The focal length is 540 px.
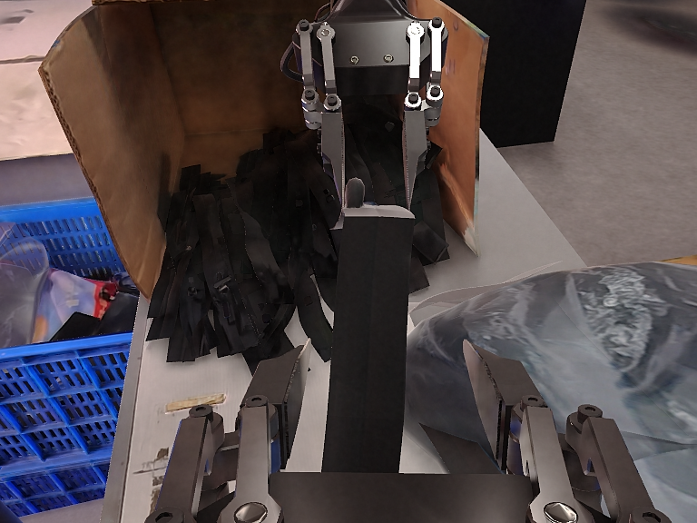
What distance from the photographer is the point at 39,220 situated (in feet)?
3.71

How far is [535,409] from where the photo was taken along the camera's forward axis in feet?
0.39

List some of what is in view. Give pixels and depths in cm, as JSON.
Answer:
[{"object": "blue plastic crate", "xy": [63, 350], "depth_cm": 82.8}]

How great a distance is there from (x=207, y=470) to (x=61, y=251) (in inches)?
48.04

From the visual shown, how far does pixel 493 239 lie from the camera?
75.9 cm

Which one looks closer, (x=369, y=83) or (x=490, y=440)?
(x=490, y=440)

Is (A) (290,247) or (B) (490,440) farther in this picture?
(A) (290,247)

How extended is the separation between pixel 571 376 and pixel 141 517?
15.19 inches

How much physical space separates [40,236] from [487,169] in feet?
3.03

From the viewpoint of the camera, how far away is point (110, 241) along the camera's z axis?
3.896 ft

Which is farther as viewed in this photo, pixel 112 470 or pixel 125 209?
pixel 125 209

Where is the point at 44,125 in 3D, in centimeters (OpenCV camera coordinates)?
(-60.1, -26.9, 109.3)

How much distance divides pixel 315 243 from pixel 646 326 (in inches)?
16.43

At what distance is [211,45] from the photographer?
0.92 meters

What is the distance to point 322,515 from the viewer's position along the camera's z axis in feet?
0.32

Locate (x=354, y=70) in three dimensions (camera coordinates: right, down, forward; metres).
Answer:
(0.004, -0.110, 0.310)

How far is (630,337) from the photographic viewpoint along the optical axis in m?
0.43

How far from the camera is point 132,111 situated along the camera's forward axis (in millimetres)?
729
